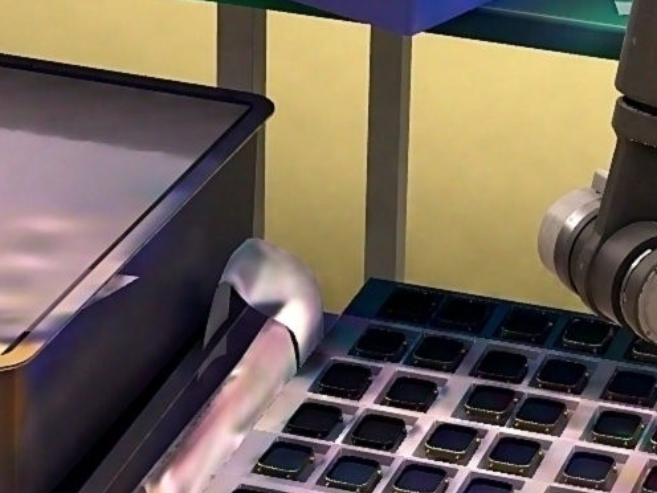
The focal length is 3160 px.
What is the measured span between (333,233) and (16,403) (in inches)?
63.24

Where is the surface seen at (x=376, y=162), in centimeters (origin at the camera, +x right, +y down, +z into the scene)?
(5.7, -10.0, 373.7)

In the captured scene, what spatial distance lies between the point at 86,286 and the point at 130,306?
0.124 meters

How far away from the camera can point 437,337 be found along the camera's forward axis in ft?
9.195

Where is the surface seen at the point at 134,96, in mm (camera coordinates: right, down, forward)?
(-178, -138, 2908)

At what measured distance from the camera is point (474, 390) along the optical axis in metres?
2.715

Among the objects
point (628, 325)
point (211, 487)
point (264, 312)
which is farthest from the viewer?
point (264, 312)

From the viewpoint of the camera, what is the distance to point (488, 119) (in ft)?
14.388

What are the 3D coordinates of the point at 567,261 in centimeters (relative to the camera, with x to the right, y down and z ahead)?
(17.5, 1.1, 230.5)

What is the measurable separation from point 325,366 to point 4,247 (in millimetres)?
318

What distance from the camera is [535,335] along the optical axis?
281.0 centimetres

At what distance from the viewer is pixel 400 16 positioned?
8.491 feet

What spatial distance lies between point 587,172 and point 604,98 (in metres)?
0.264

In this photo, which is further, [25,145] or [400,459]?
[25,145]

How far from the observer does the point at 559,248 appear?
2314 mm

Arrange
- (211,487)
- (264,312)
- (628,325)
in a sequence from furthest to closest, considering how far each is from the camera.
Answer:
(264,312), (211,487), (628,325)

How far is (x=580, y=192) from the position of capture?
2.340 m

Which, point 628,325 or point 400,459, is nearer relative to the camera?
point 628,325

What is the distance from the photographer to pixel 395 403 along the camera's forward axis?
2.693m

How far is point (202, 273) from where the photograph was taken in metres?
2.819

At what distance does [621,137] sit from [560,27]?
40.2cm

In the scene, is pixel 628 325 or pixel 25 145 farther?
pixel 25 145

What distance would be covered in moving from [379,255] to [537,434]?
3.782 ft
